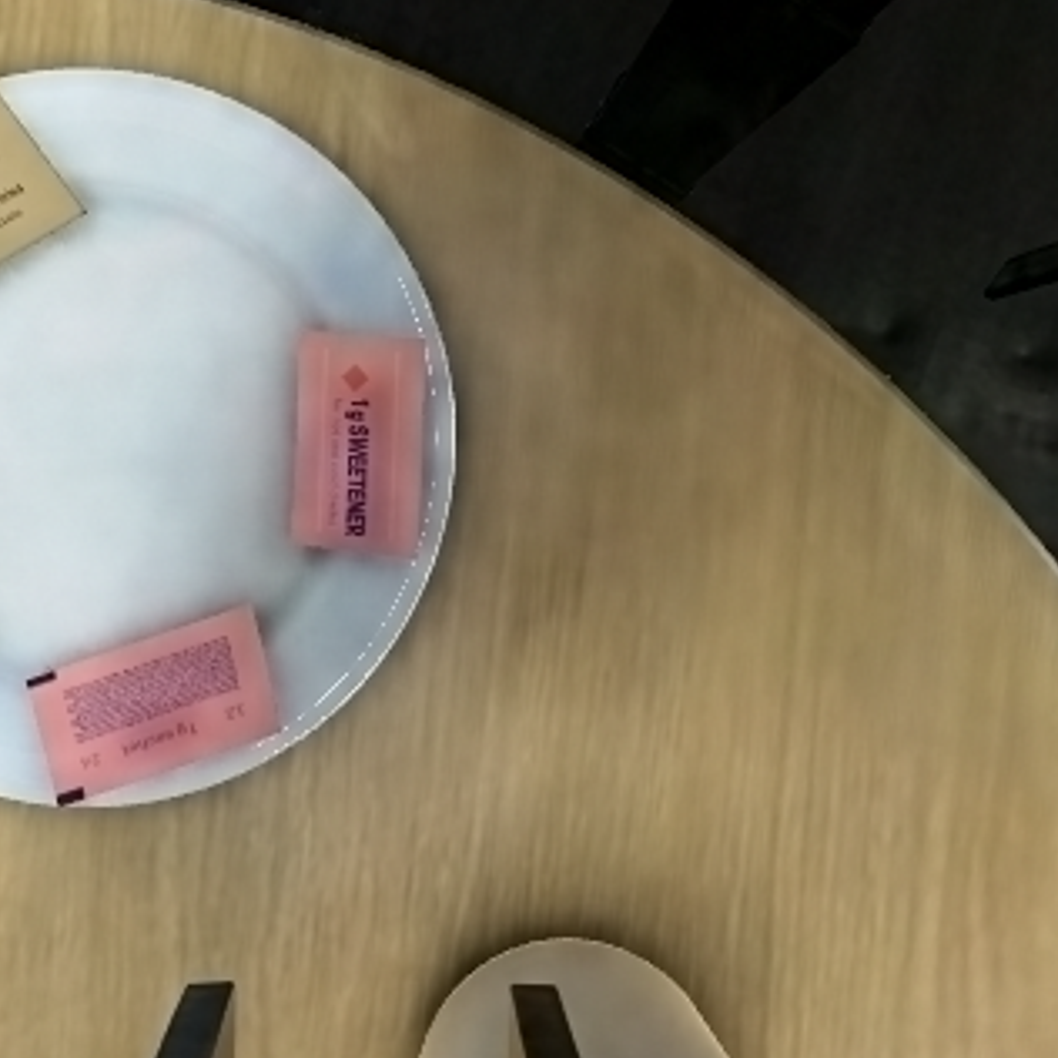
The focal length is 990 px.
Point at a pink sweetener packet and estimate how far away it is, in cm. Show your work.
Position in the image: (339, 400)
Endpoints: (354, 552), (363, 334)
Size in the image = sqrt((363 - 354)^2 + (552 - 334)^2) = 218 px
Real size: about 5.6 cm
Distance from the camera = focal length * real size / size in the image = 990 * 5.6 / 218 = 25.4 cm
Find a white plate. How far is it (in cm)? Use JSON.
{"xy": [45, 513], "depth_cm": 26.4}
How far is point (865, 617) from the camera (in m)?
0.27
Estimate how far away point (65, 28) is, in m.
0.26
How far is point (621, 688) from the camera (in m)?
0.27
